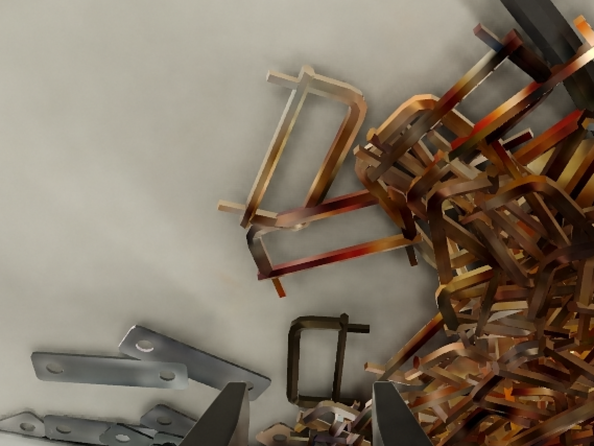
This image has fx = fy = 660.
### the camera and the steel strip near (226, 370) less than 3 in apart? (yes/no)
No.

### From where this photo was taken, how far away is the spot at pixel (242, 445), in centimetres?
13.7 cm.

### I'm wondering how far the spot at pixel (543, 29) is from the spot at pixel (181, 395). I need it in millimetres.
123 mm.

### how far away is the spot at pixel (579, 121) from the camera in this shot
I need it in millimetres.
109 mm.

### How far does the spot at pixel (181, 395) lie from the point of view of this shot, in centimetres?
17.2 cm.

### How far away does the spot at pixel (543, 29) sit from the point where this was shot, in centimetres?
9.8 cm.

